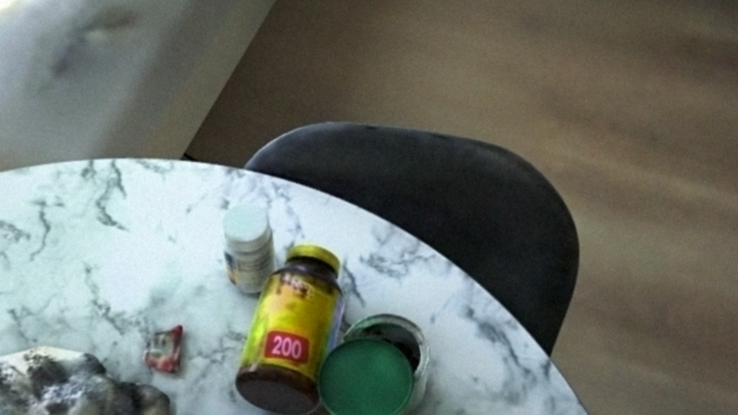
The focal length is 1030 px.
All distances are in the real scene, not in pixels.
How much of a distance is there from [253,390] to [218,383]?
2.69 inches

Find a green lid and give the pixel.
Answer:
(353, 381)

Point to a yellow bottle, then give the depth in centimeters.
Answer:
(290,317), 96.9 centimeters

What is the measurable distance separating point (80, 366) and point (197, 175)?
0.857 ft

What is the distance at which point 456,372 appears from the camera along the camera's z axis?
1.03 m

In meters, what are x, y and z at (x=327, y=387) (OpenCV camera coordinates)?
(-0.037, 0.164, 0.938)

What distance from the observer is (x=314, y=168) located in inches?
45.98

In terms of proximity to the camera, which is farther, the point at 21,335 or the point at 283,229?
the point at 283,229

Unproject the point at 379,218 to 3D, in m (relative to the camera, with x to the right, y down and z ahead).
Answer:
(0.011, 0.012, 1.136)

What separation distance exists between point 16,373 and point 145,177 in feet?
0.89

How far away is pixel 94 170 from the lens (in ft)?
3.83

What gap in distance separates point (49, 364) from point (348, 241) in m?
0.33

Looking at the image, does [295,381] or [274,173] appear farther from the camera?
[274,173]

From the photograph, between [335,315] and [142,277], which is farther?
[142,277]

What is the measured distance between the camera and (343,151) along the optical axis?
114.9 cm

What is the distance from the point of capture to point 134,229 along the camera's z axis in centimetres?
112.2

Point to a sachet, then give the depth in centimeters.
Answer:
(157, 346), 102.9 centimeters

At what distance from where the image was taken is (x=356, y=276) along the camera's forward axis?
1091mm

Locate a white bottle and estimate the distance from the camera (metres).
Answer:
(243, 243), 1.002 metres

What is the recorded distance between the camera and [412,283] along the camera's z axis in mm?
1087

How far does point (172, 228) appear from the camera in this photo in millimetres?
1124
